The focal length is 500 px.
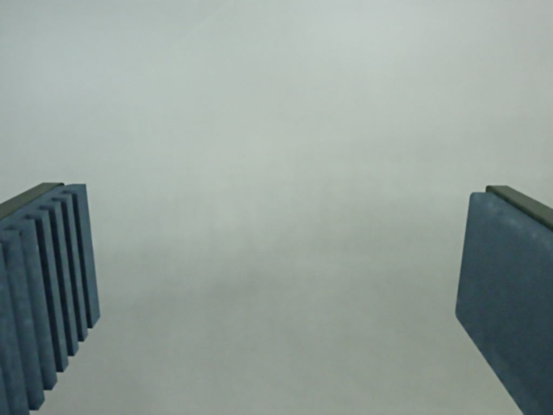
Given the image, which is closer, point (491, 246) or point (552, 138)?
point (491, 246)

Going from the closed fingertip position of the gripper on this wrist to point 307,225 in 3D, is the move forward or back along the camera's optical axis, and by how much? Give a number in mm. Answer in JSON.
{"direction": "forward", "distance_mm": 85}

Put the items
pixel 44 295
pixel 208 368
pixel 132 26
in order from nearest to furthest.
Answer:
pixel 44 295, pixel 132 26, pixel 208 368

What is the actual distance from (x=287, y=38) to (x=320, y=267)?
76 millimetres

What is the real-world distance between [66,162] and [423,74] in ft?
0.40

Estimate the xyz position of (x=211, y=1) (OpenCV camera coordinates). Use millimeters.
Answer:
(-20, -65, 156)

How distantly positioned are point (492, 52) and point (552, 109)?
1.04 inches

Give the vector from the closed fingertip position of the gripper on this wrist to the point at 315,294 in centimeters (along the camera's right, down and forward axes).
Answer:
(1.4, 2.3, 8.9)

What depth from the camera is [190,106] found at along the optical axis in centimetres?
16.2

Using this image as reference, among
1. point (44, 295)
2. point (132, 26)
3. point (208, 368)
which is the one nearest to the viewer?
point (44, 295)

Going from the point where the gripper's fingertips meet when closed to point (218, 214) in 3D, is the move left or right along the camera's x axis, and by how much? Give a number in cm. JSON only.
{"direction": "left", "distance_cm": 2.0}

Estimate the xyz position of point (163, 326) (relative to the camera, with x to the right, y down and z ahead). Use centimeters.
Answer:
(-4.1, 4.3, 17.8)

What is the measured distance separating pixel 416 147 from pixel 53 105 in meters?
0.12

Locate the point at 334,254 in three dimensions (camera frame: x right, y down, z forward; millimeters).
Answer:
(20, 16, 170)

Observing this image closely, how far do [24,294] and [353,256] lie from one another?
123 mm

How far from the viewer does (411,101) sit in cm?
15.9

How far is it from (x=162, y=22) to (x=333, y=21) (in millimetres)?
54

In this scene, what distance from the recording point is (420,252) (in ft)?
0.55

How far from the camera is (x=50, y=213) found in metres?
0.07

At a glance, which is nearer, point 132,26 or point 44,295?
point 44,295

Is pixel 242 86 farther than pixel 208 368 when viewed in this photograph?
No

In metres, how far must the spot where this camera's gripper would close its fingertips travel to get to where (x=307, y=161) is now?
0.08

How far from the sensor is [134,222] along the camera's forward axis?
17.1 centimetres

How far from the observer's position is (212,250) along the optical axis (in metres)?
0.17

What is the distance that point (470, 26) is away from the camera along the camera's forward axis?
0.15 metres

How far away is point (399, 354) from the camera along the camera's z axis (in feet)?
0.58

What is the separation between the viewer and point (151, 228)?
0.17m
